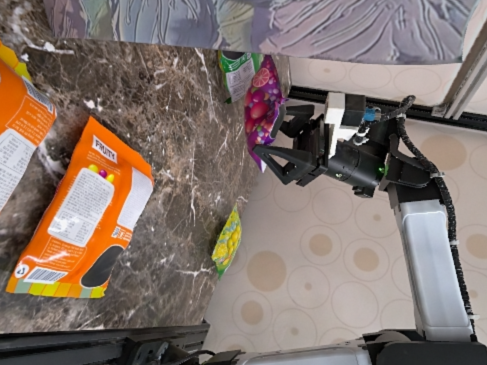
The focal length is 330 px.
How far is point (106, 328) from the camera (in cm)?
43.6
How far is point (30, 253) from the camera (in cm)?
26.5
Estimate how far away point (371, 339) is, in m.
0.479
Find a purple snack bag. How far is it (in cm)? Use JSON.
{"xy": [266, 123], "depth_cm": 45.4}
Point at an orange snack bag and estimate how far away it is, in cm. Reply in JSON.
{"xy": [98, 173], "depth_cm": 30.1}
